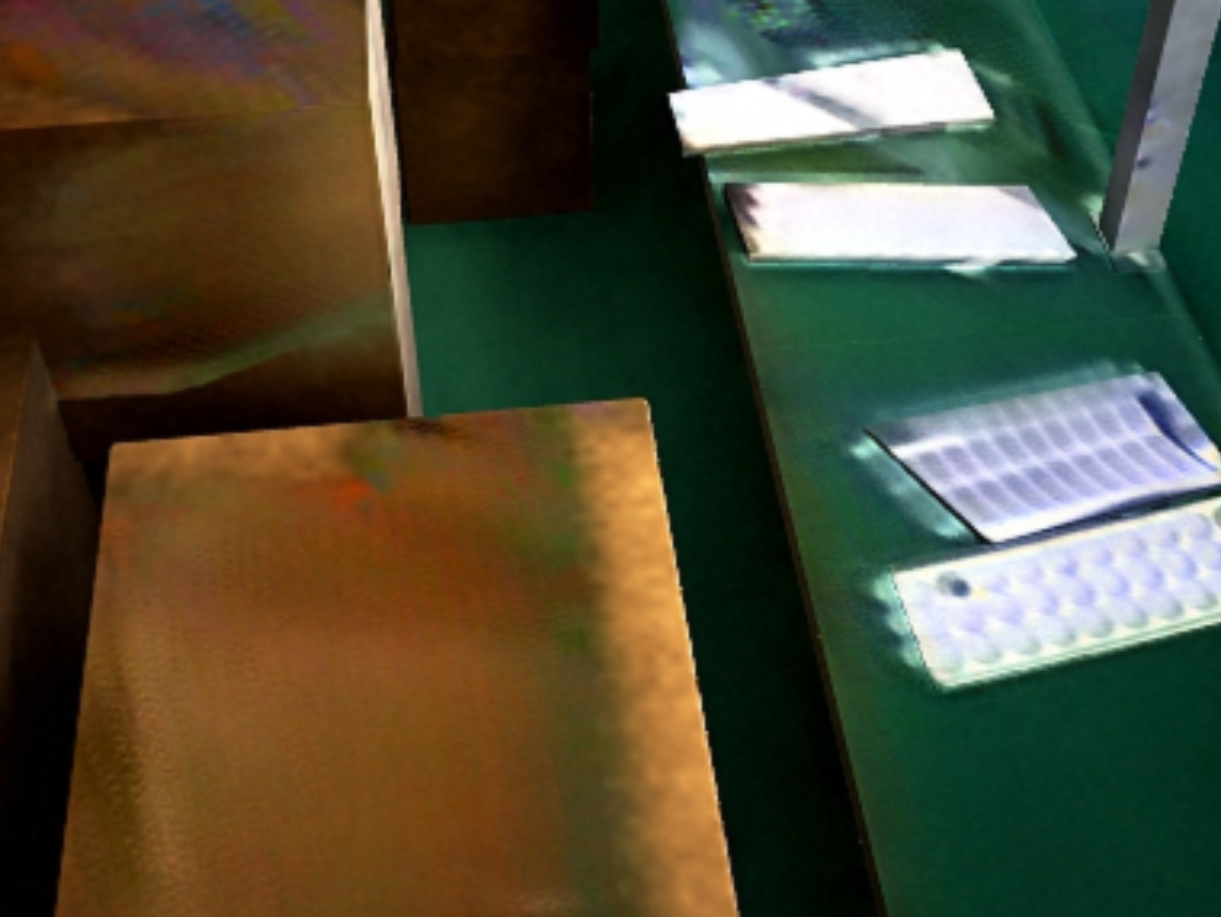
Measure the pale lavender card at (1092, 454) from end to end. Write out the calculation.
Real span ≈ 22.6 cm
Endpoints: (924, 487), (1204, 433)
Span in pixels = √((1204 - 924)² + (487 - 433)²) = 285 px
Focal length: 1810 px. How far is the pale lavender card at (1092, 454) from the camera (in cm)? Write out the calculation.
Depth = focal length × real span / span in pixels = 1810 × 22.6 / 285 = 143.5 cm
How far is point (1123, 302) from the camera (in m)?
1.498
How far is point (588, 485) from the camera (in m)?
1.456
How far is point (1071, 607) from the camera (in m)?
1.269
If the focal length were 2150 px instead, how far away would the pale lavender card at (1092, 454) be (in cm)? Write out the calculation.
Depth = focal length × real span / span in pixels = 2150 × 22.6 / 285 = 170.5 cm
